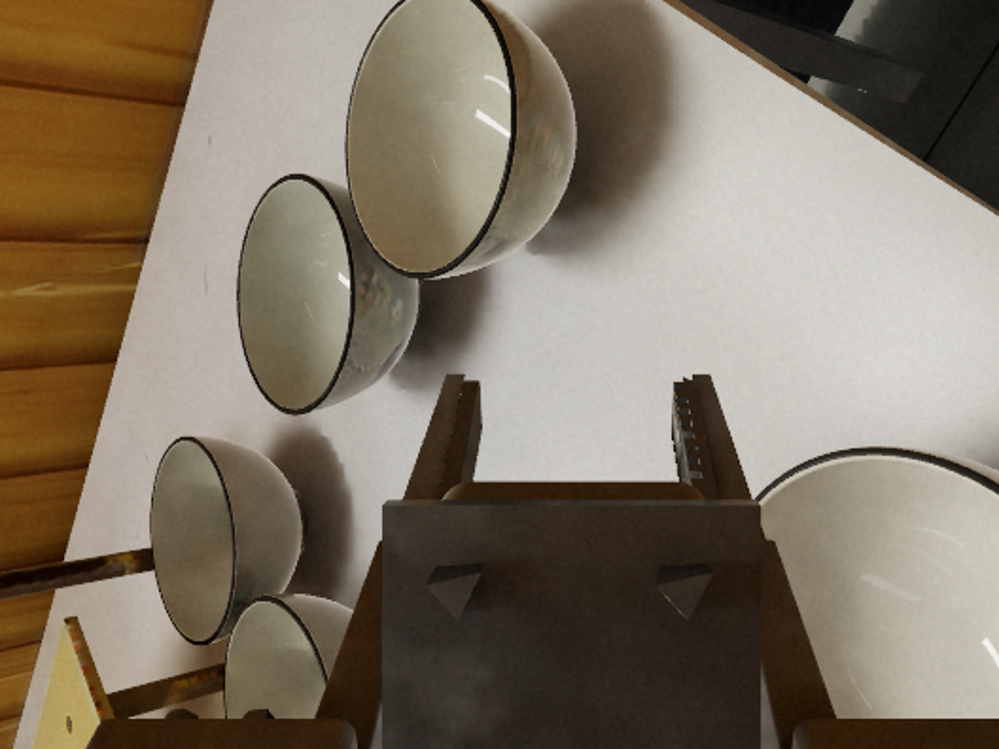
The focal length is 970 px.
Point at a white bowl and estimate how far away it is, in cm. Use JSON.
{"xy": [241, 504], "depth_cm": 50.9}
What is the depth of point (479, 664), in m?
0.069
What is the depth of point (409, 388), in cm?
49.6
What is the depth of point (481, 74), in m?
0.421
